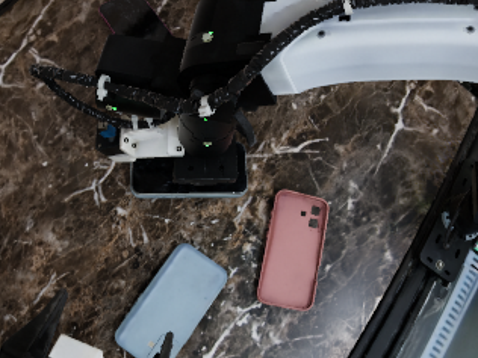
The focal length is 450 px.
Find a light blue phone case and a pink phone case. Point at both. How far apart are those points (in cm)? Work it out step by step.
Light blue phone case: pixel (176, 308), depth ≈ 50.0 cm
Pink phone case: pixel (280, 260), depth ≈ 56.3 cm
Offset in the image plane ≈ 13.0 cm
Depth offset = 56.3 - 50.0 = 6.3 cm
Distance = √(offset in the image plane² + depth offset²) = √(13.0² + 6.3²) = 14.4 cm
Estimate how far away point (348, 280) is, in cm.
58.5
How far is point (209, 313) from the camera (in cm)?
52.0
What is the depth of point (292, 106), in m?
0.640
